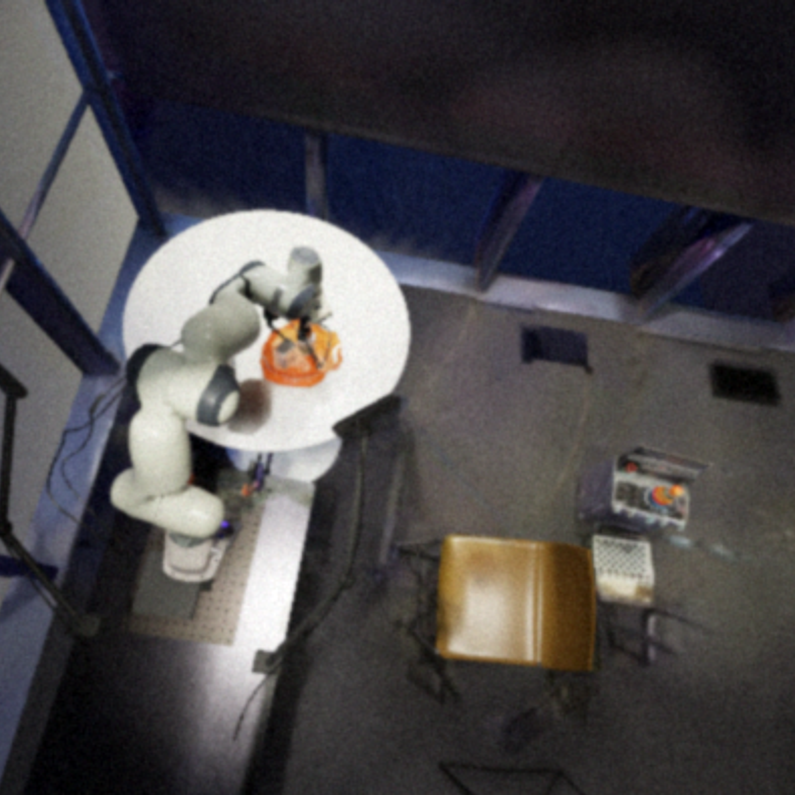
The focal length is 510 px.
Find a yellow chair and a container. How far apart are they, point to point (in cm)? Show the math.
Yellow chair: pixel (518, 604), depth ≈ 180.9 cm
Container: pixel (602, 578), depth ≈ 260.8 cm
Difference in the image plane ≈ 64.1 cm
Depth difference = 260.8 − 180.9 = 79.9 cm
Total distance = √(difference in the image plane² + depth difference²) = √(64.1² + 79.9²) = 102.4 cm
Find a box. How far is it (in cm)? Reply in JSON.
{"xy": [616, 496], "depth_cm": 238.8}
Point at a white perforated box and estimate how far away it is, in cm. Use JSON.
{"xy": [614, 552], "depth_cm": 263.6}
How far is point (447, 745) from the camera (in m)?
2.247
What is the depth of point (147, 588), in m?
1.400
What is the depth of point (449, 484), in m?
2.665
